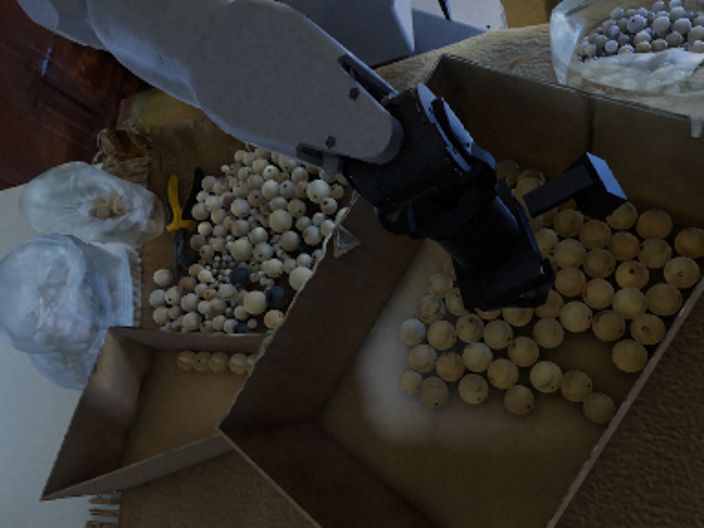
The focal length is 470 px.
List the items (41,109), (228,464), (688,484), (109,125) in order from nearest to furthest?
1. (688,484)
2. (228,464)
3. (41,109)
4. (109,125)

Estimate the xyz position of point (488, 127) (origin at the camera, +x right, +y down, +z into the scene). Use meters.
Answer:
(0.142, -0.142, 0.483)

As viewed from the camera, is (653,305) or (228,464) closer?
(653,305)

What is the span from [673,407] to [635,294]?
0.347 feet

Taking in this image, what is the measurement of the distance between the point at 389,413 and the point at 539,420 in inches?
6.08

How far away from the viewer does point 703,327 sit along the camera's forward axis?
41.1cm

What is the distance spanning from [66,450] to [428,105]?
566 millimetres

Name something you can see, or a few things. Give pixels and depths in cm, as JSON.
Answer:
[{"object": "clear plastic bag", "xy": [72, 200], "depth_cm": 73.3}, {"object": "bluish plastic bag", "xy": [61, 338], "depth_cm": 51.7}, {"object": "wooden bead", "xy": [697, 244], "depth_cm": 40.2}]

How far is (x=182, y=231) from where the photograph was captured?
71.7 cm

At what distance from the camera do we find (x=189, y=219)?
2.345 feet

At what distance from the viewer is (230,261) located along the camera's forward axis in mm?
675

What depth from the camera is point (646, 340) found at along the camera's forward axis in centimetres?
40.3

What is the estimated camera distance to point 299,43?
291mm

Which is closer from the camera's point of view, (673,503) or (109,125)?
(673,503)

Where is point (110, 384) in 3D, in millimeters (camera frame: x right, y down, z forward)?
(-295, 147, 607)

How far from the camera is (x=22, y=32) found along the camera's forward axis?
1674 millimetres

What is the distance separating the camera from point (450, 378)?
470 millimetres

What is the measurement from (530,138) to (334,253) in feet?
0.73
